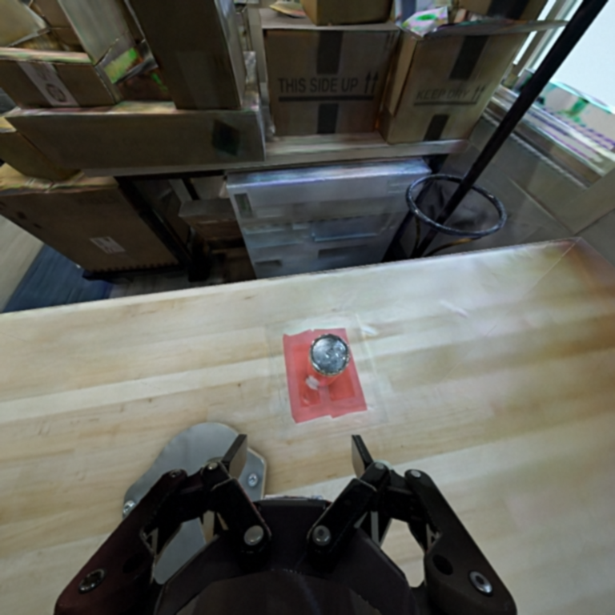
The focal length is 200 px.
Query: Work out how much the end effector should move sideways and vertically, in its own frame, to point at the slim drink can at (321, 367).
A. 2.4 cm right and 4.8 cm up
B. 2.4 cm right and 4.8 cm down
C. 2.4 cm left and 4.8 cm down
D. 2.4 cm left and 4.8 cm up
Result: A
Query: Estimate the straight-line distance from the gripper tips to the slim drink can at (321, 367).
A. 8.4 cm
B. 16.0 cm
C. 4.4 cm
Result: A
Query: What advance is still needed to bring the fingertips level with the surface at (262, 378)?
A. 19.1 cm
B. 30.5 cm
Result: A
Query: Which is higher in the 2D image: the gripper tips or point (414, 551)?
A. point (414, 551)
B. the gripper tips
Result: B
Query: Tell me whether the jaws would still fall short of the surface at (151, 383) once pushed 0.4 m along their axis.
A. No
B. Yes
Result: A
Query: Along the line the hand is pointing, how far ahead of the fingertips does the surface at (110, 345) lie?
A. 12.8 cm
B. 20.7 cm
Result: B
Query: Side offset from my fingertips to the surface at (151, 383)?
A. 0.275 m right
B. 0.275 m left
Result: B
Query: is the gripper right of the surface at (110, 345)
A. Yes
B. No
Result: A
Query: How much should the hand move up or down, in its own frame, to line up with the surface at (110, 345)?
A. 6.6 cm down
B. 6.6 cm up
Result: B
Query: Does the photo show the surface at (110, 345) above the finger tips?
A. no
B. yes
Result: B
